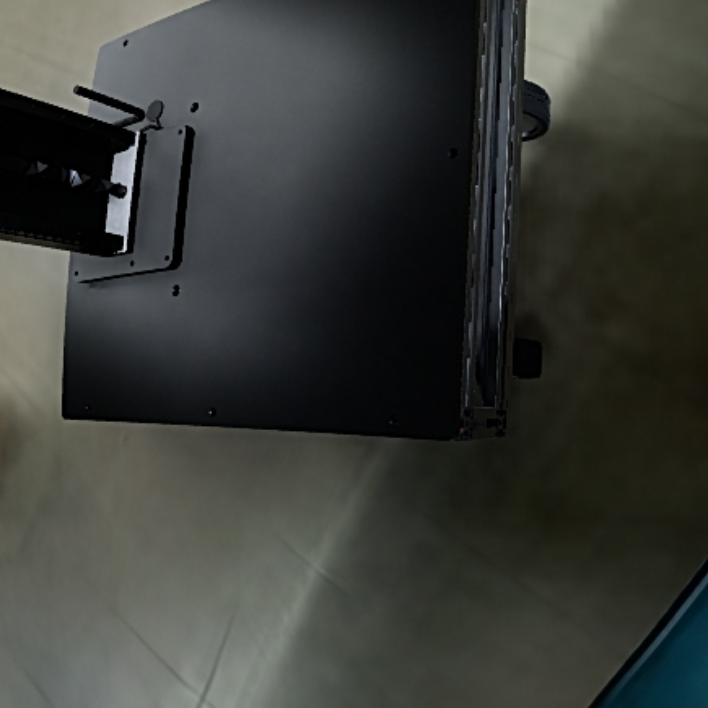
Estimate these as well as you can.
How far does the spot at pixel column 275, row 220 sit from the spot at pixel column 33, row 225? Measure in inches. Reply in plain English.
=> I'd say 9.7 inches.
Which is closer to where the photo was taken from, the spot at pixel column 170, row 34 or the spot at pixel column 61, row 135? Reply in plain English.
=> The spot at pixel column 61, row 135 sits closer.
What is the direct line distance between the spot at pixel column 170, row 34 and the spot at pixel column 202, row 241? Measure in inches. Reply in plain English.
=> I'd say 11.9 inches.
